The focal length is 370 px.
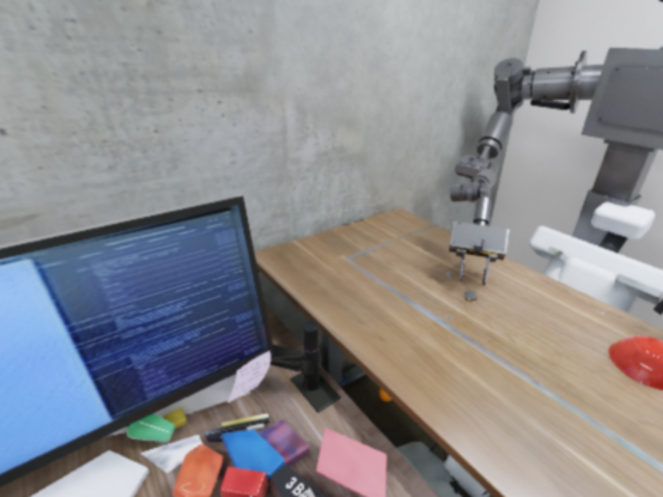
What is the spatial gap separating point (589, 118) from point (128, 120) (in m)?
1.484

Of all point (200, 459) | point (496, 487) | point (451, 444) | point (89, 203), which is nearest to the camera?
point (496, 487)

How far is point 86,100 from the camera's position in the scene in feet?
3.019

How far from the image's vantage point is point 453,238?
1.079 meters

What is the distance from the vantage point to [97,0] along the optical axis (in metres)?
0.864

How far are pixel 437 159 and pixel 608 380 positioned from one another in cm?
116.7

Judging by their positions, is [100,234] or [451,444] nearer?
[100,234]

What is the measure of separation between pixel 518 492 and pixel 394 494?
0.240 metres

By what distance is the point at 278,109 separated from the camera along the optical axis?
1172mm

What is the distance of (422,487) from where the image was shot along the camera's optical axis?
2.338 feet

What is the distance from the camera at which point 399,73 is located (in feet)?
4.499

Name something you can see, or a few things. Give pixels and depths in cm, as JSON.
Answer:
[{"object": "pink rectangular slab", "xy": [337, 458], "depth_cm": 72.1}, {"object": "red bowl", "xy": [659, 369], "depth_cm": 74.0}]

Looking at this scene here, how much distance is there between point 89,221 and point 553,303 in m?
1.301

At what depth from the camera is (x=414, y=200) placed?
1.701m

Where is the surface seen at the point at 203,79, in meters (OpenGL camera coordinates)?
(-0.329, 0.449, -1.031)

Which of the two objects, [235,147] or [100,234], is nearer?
[100,234]

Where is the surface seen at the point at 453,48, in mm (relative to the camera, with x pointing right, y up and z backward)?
(516, 819, -1472)

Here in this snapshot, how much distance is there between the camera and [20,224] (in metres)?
0.946
